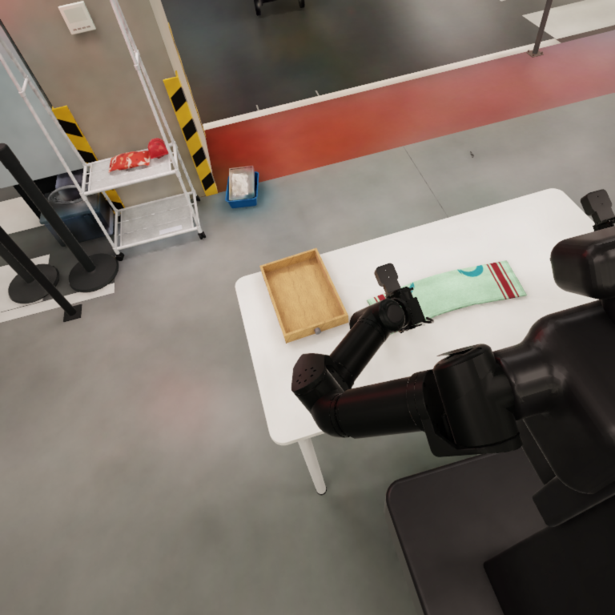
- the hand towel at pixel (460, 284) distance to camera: 1.4 meters
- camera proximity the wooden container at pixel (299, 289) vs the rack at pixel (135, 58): the wooden container
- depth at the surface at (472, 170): 2.9 meters
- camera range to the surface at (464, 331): 1.3 meters
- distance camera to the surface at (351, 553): 1.7 meters
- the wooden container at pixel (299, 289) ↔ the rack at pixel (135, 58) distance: 1.5 meters
